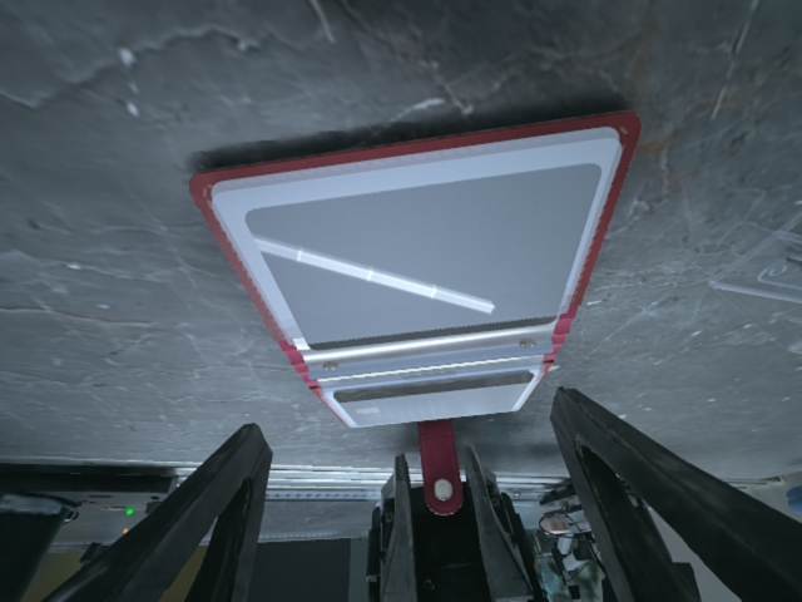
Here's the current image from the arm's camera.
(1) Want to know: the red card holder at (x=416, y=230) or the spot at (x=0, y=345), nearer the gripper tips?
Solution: red card holder
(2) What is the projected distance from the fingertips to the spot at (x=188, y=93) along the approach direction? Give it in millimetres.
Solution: 18
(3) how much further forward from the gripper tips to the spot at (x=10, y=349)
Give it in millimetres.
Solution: 41
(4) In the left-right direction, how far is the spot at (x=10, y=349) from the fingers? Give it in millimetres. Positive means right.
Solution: -158
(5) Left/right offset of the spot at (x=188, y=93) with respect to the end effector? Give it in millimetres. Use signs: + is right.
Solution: -47
